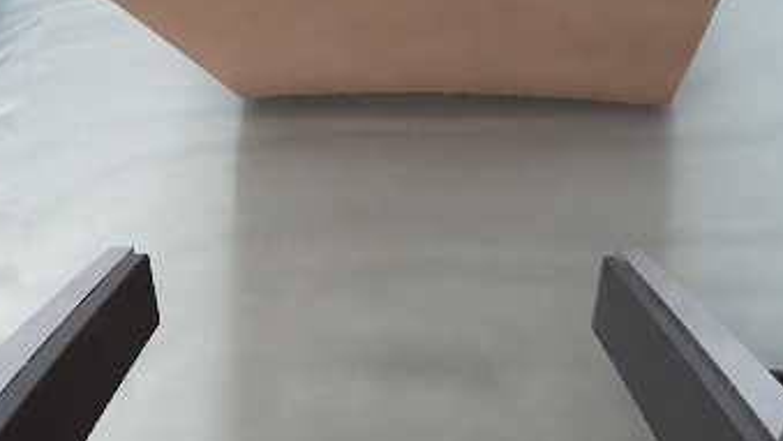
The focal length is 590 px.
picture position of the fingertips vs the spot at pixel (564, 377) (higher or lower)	higher
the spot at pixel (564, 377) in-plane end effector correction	right 5.3 centimetres; down 5.2 centimetres
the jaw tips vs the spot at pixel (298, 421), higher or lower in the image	higher
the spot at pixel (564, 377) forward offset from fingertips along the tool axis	5.3 centimetres
